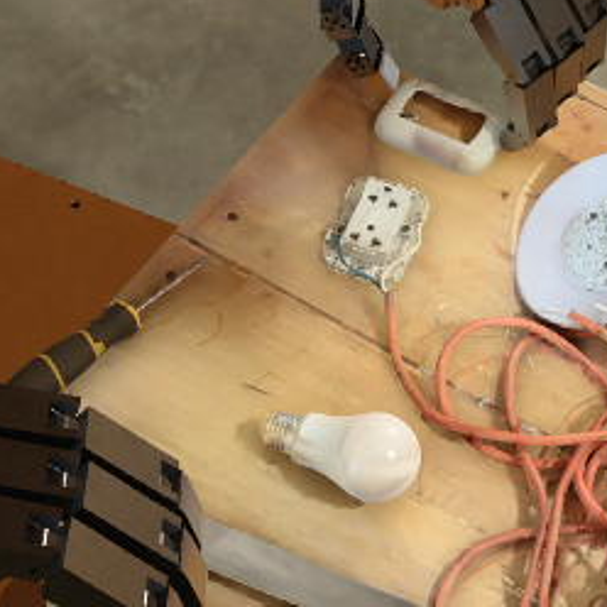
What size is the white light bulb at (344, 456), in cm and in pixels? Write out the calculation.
Actual size: about 8.9 cm
Edges: (291, 456), (420, 456)
Size in pixels = 420 - 291 = 129 px
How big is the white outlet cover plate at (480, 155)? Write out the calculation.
Actual size: about 9.6 cm
Edges: (387, 104), (496, 151)
Size in pixels = sqrt((496 - 387)^2 + (151 - 104)^2) = 119 px
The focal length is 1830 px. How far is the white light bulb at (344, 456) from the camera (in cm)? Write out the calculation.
Depth = focal length * actual size / size in pixels = 1830 * 8.9 / 129 = 126.3 cm
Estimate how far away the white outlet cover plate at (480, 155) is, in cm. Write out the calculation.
Depth = focal length * actual size / size in pixels = 1830 * 9.6 / 119 = 147.6 cm
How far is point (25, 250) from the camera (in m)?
1.847
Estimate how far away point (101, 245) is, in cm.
186.2
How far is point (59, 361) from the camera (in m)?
1.252
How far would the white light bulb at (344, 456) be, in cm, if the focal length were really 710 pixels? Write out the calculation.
Depth = focal length * actual size / size in pixels = 710 * 8.9 / 129 = 49.0 cm
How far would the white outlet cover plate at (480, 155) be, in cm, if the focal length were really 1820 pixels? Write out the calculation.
Depth = focal length * actual size / size in pixels = 1820 * 9.6 / 119 = 146.8 cm
